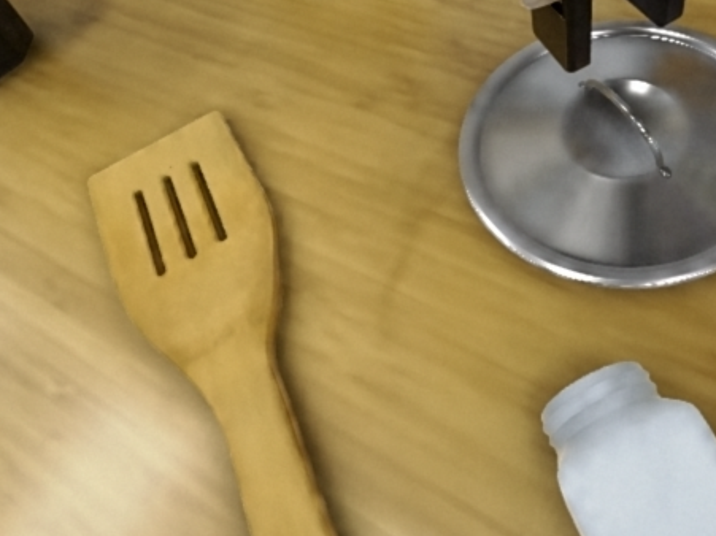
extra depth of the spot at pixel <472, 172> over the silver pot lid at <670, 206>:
3 centimetres.
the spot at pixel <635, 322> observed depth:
19 centimetres.
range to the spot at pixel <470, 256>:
22 centimetres.
